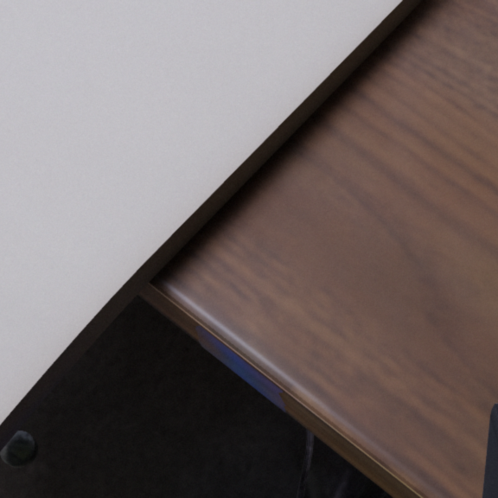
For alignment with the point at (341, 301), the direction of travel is right.
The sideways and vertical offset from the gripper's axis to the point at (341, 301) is 4.3 centimeters to the right and 3.5 centimeters down.
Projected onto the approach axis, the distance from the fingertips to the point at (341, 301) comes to 13.4 centimeters.
